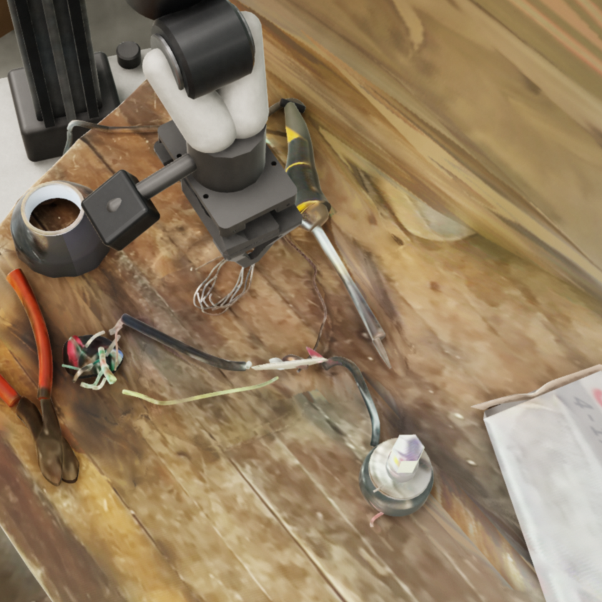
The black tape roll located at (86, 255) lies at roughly 96.2 cm from the camera.
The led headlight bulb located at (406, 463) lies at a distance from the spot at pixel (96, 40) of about 155.5 cm.
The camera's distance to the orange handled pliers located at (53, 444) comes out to 90.4 cm.
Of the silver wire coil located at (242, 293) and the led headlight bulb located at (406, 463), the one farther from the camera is the silver wire coil.
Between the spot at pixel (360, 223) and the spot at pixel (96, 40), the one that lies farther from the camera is the spot at pixel (96, 40).
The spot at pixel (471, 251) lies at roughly 101.1 cm from the camera.
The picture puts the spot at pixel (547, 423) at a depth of 92.3 cm.
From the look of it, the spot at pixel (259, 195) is 84.1 cm from the camera.
